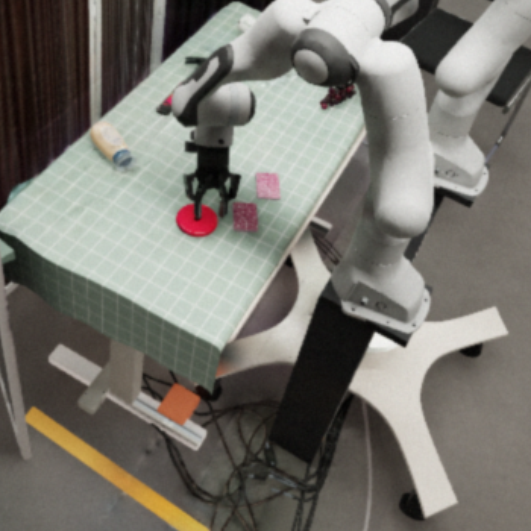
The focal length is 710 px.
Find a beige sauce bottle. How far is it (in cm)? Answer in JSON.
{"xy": [105, 132], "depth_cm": 180.4}
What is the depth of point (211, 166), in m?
1.622
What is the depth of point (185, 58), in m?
2.118
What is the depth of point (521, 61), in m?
2.833
